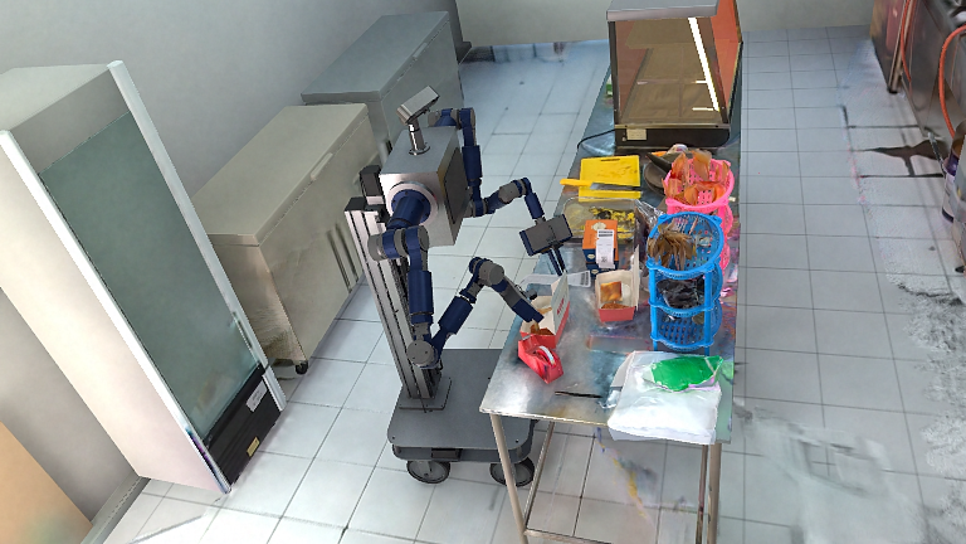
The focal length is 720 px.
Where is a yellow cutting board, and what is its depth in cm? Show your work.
Position in the image: (598, 169)
Endpoints: (581, 170), (638, 170)
Span in pixels = 638 − 581 = 57 px
Physical span ≈ 24.1 cm
Distance from the camera = focal length × physical span ÷ span in pixels = 720 × 24.1 ÷ 57 = 304.4 cm
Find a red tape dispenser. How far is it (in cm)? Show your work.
Position in the image: (540, 363)
Endpoints: (520, 338), (559, 377)
Span in pixels = √((559 − 520)² + (377 − 338)²) = 55 px
Physical span ≈ 16.8 cm
Distance from the camera = focal length × physical span ÷ span in pixels = 720 × 16.8 ÷ 55 = 219.9 cm
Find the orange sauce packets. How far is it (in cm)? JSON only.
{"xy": [681, 165], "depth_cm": 235.1}
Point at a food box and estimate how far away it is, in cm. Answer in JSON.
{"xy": [634, 280], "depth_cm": 234.6}
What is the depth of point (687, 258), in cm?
203.6
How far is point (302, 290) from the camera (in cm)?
337.6
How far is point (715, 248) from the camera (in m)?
2.054
